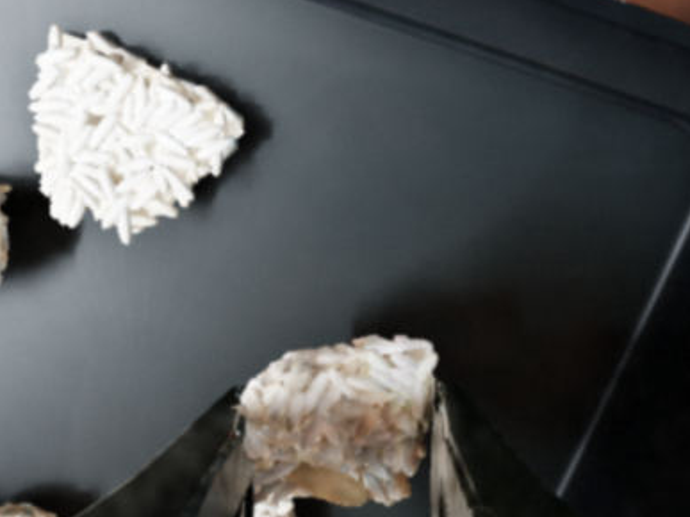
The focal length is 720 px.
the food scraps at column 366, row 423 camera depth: 9.7 cm
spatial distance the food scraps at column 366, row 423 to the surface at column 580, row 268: 5.3 cm
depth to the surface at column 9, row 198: 12.3 cm
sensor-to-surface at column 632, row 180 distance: 12.1 cm
